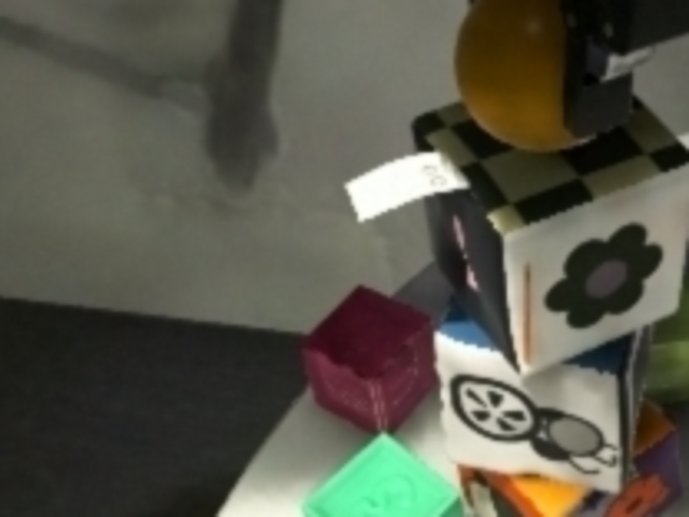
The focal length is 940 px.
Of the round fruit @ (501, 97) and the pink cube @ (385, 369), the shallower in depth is the round fruit.
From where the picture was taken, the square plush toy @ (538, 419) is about 37.9 cm away.
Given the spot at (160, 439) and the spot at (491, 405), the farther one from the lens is the spot at (160, 439).
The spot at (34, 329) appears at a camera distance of 174.4 cm.
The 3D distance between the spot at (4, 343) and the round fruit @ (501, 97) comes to 158.3 cm.
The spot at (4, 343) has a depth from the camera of 173.3 cm.
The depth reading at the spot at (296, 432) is 55.5 cm.
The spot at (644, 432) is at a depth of 42.3 cm.
